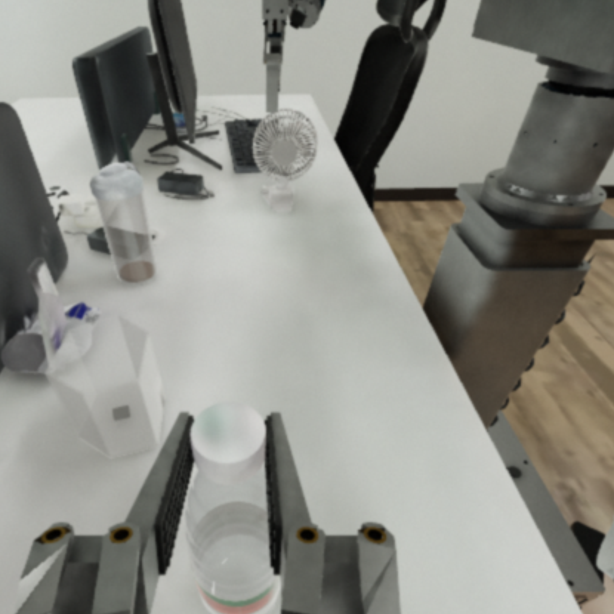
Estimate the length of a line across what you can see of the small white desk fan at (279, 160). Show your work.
Physical size ≈ 12.6 cm
Edge pixels: (254, 160), (313, 160)
Size in pixels = 313 - 254 = 59 px
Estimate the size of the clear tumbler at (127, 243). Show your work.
Physical size ≈ 13.7 cm
Edge pixels: (120, 200), (135, 284)
Size in pixels = √((135 - 120)² + (284 - 200)²) = 85 px
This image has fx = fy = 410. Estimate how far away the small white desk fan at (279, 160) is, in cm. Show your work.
Depth = focal length × physical size / size in pixels = 410 × 12.6 / 59 = 87.6 cm
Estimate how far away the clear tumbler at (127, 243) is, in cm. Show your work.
Depth = focal length × physical size / size in pixels = 410 × 13.7 / 85 = 66.1 cm
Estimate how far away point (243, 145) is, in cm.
115.3
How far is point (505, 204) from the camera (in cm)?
49.9
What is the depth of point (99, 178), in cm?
57.7
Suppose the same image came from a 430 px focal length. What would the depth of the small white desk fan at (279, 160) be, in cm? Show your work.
Depth = focal length × physical size / size in pixels = 430 × 12.6 / 59 = 91.8 cm
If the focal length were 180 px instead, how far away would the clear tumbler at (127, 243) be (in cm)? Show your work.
Depth = focal length × physical size / size in pixels = 180 × 13.7 / 85 = 29.0 cm
